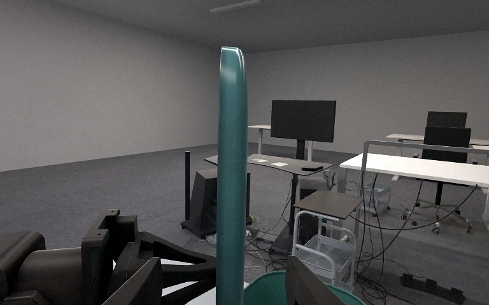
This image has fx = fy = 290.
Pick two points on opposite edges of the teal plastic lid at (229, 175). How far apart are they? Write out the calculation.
Actual size ≈ 1.2 cm
Edge pixels: (217, 175), (247, 176)
Size in the image = √((247 − 217)² + (176 − 175)²) = 30 px
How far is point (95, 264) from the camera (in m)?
0.201
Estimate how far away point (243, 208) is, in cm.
11.1
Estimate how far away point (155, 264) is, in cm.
9.5
